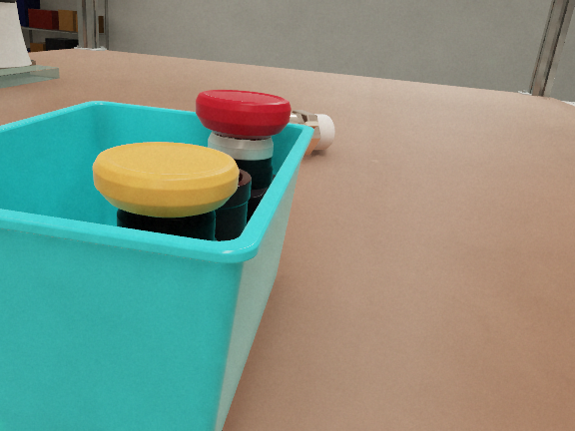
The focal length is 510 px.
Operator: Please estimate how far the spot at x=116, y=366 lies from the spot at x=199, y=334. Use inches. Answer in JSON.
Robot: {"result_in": 1.0}
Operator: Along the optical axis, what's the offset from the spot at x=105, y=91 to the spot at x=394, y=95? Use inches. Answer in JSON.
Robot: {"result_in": 10.7}
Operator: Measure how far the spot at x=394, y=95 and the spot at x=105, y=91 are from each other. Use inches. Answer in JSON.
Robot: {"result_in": 21.6}
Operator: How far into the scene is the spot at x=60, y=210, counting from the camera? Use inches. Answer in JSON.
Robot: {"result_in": 8.5}
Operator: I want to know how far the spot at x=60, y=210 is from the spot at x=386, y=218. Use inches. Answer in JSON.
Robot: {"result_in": 8.4}
